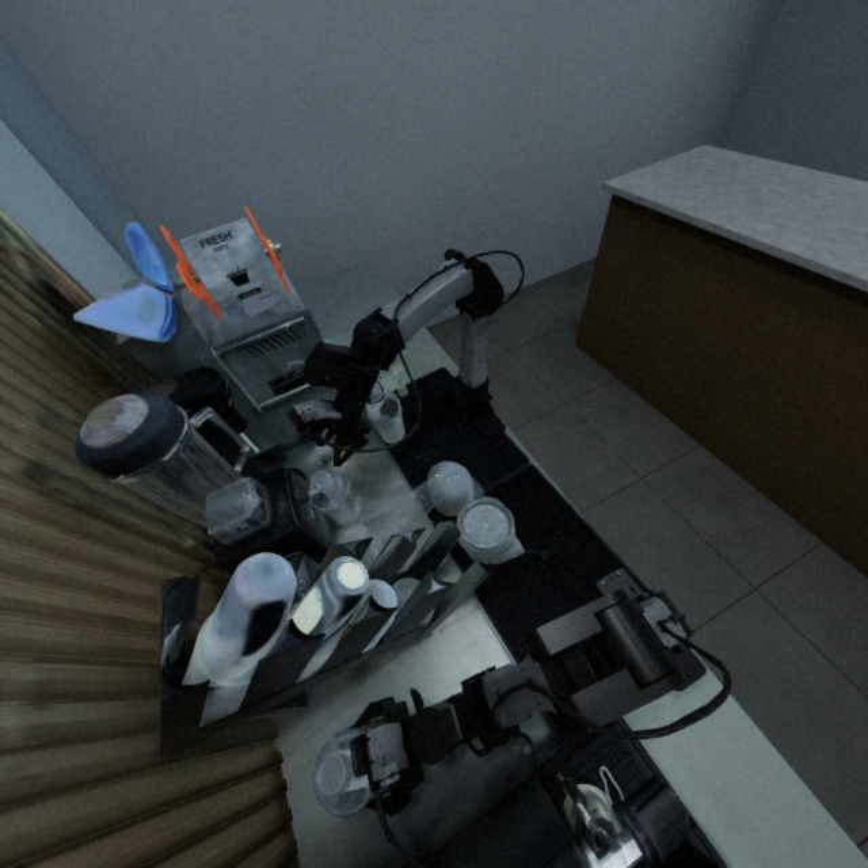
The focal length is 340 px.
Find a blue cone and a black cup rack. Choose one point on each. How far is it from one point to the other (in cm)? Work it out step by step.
Blue cone: pixel (149, 312), depth ≈ 58.3 cm
Black cup rack: pixel (183, 704), depth ≈ 33.0 cm
Gap in the image plane ≈ 52.3 cm
Depth gap = 58.3 - 33.0 = 25.3 cm
Total distance = √(gap in the image plane² + depth gap²) = √(52.3² + 25.3²) = 58.1 cm
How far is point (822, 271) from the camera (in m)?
1.101
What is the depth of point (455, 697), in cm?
52.2
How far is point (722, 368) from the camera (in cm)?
156.8
